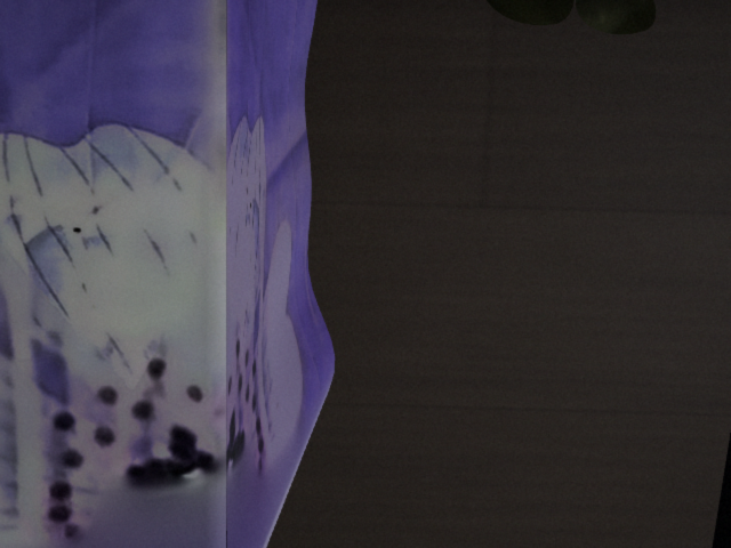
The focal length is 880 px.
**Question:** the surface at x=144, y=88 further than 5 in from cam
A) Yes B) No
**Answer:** A

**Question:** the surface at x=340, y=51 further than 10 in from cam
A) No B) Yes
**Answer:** B

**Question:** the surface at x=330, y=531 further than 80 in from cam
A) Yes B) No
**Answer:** B

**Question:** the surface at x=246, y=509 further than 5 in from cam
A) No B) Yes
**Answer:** B

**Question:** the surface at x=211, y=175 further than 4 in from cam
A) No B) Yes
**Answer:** B

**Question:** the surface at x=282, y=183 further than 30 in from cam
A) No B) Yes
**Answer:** A

